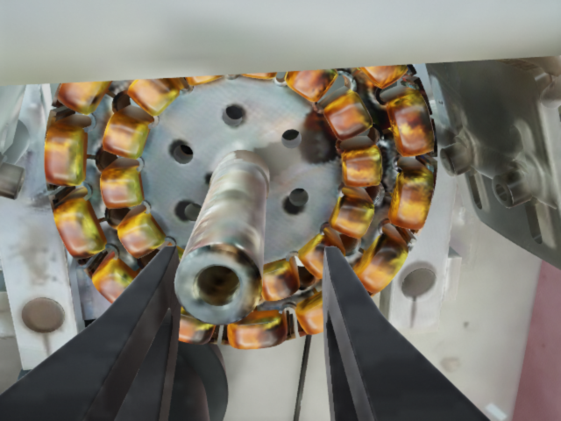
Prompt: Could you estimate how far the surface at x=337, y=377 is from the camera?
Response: about 12 cm

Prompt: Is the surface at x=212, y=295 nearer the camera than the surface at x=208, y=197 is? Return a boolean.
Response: true

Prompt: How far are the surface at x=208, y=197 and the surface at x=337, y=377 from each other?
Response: about 6 cm

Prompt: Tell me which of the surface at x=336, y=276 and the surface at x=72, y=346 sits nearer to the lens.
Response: the surface at x=72, y=346

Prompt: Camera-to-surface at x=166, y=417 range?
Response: about 13 cm

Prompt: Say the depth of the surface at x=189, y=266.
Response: about 11 cm

